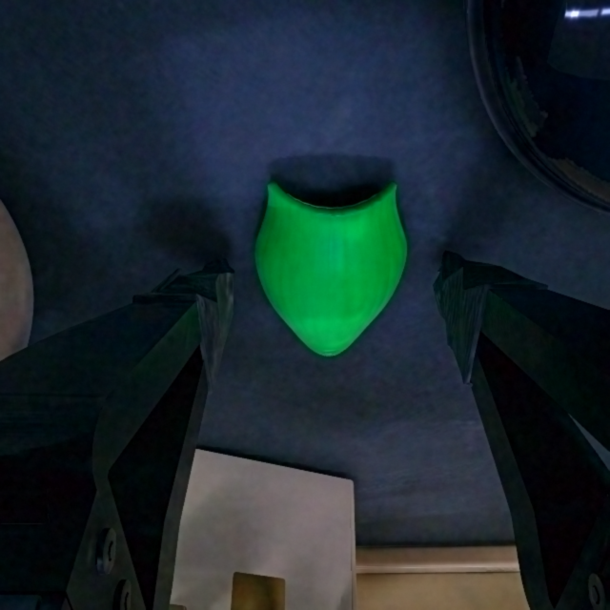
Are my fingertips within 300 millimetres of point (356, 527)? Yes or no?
yes
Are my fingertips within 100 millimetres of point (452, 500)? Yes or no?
no
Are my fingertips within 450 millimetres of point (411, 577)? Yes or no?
yes
